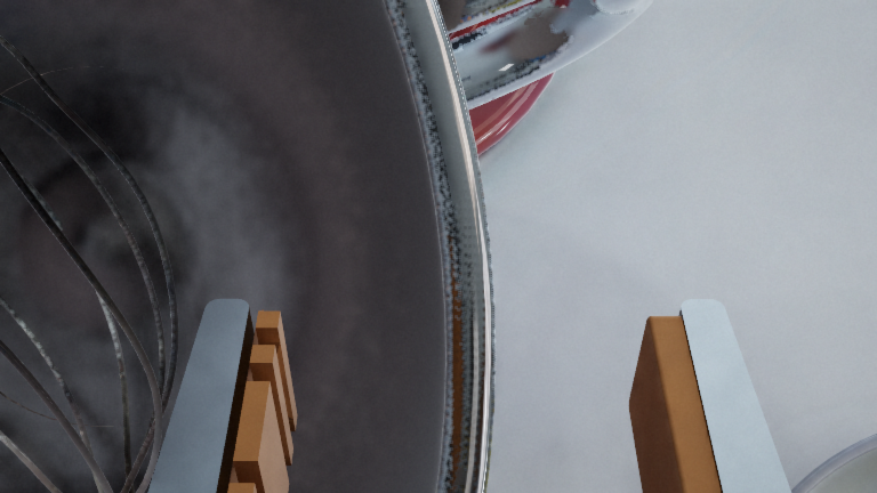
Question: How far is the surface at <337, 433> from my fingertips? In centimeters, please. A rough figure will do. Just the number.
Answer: 16

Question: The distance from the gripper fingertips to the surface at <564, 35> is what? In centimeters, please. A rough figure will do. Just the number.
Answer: 14

